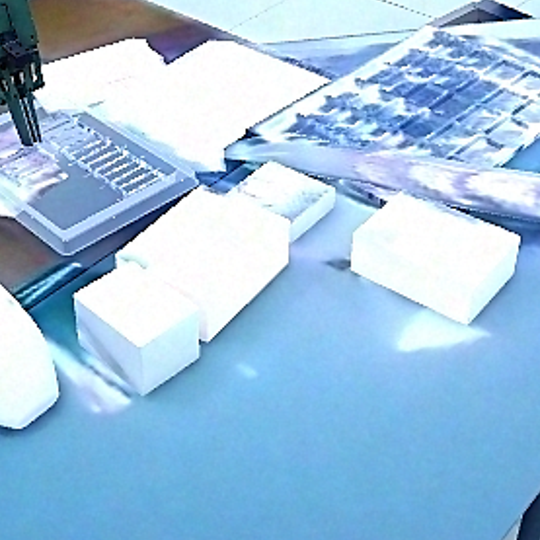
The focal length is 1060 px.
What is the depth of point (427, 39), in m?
1.716
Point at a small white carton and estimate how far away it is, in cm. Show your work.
Position in the image: (166, 334)
Edges: (88, 284), (186, 365)
Span in the image = √((186 - 88)² + (365 - 284)²) = 127 px
Physical span ≈ 13.7 cm
Distance = focal length · physical span / span in the image = 1060 · 13.7 / 127 = 114.3 cm
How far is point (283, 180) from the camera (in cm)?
136.9
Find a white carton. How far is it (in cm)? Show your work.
Position in the image: (223, 229)
Edges: (169, 210), (255, 296)
Span in the image = √((255 - 169)² + (296 - 210)²) = 122 px
Physical span ≈ 14.3 cm
Distance = focal length · physical span / span in the image = 1060 · 14.3 / 122 = 124.2 cm
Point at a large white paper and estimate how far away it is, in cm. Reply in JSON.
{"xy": [213, 98], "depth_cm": 159.5}
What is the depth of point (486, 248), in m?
1.200
